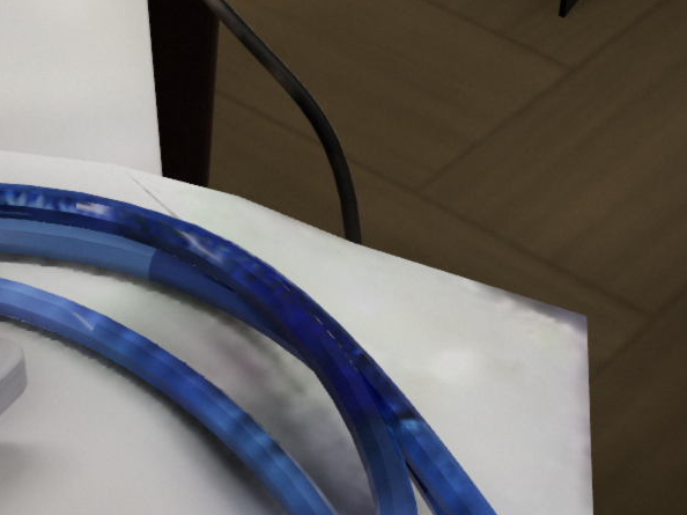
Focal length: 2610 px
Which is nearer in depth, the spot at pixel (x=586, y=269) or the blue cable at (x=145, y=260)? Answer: blue cable at (x=145, y=260)
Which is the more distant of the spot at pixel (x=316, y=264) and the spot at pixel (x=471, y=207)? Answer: spot at pixel (x=471, y=207)
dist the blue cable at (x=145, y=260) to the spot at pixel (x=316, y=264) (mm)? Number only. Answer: 37
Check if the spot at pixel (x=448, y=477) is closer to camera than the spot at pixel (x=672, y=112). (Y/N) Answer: Y.
